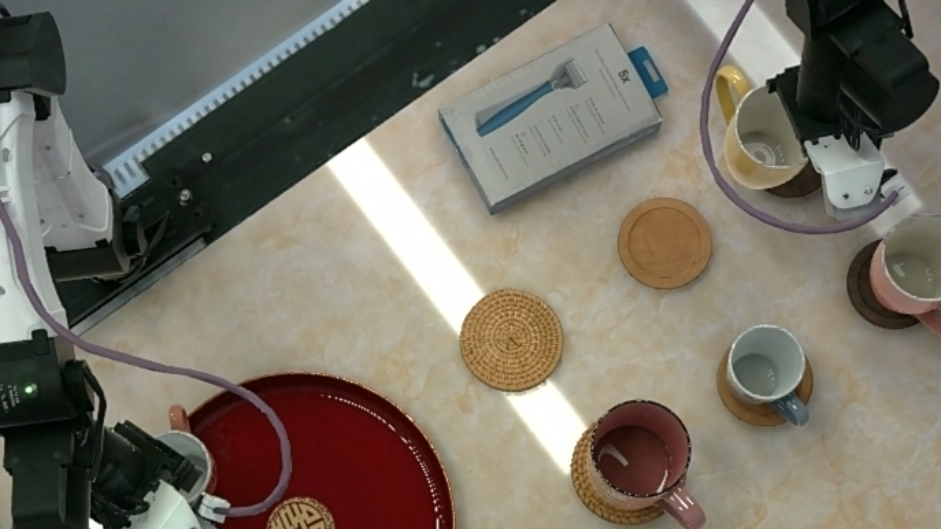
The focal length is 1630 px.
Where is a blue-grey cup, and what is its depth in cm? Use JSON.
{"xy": [764, 369], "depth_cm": 155.6}
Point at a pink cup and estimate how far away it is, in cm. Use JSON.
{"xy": [655, 436], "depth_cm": 154.8}
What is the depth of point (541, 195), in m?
1.605
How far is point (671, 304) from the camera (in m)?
1.583
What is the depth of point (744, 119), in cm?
152.6
